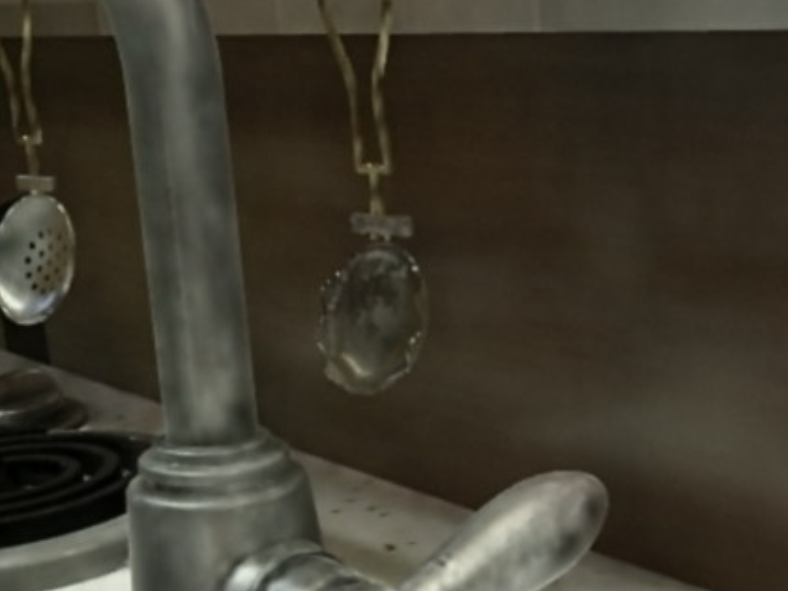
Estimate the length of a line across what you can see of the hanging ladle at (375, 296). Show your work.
Physical size ≈ 4.0 cm
Endpoints: (359, 394), (385, 243)
Size in pixels = sqrt((385 - 359)^2 + (394 - 243)^2) = 153 px
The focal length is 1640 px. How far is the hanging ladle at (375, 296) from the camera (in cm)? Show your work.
Distance = focal length * physical size / size in pixels = 1640 * 4.0 / 153 = 42.9 cm
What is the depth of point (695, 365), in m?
0.416
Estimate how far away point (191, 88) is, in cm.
31.4
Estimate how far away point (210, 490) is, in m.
0.331
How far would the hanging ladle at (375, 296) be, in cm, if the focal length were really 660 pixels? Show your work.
Distance = focal length * physical size / size in pixels = 660 * 4.0 / 153 = 17.3 cm
